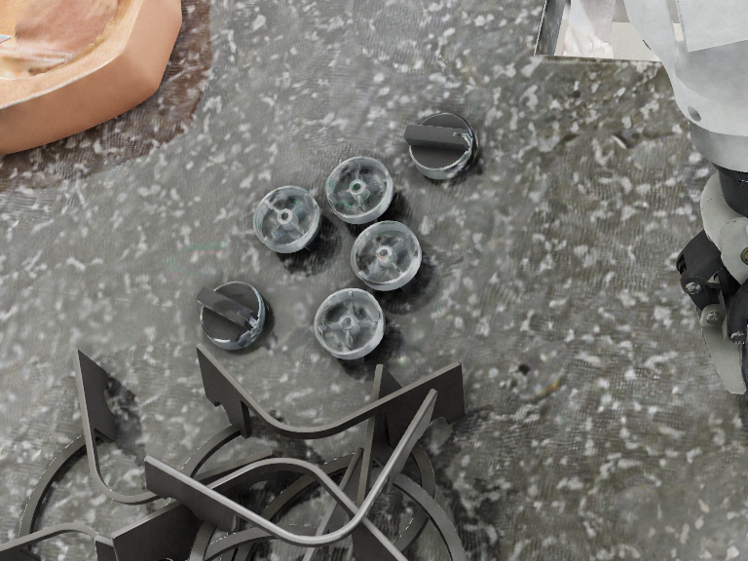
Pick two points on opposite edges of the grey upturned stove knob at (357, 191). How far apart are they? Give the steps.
True span ~ 4.3 cm
Edge pixels: (340, 217), (379, 160)
Span in the image = sqrt((379 - 340)**2 + (217 - 160)**2) = 69 px
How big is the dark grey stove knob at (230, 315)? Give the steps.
True span ~ 4.3 cm
Edge pixels: (200, 321), (268, 309)
Span in the image = sqrt((268 - 200)**2 + (321 - 309)**2) = 69 px
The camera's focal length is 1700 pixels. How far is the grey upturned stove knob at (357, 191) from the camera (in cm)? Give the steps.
Depth = focal length * true span / span in the image = 1700 * 4.3 / 69 = 105.9 cm
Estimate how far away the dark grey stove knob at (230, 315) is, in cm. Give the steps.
Depth = focal length * true span / span in the image = 1700 * 4.3 / 69 = 105.9 cm
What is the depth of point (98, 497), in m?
1.032
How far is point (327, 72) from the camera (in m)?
1.107
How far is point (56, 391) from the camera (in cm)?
107.4
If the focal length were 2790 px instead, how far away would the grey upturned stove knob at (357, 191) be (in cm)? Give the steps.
Depth = focal length * true span / span in the image = 2790 * 4.3 / 69 = 173.9 cm
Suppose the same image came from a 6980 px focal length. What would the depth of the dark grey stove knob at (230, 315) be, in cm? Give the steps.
Depth = focal length * true span / span in the image = 6980 * 4.3 / 69 = 435.0 cm
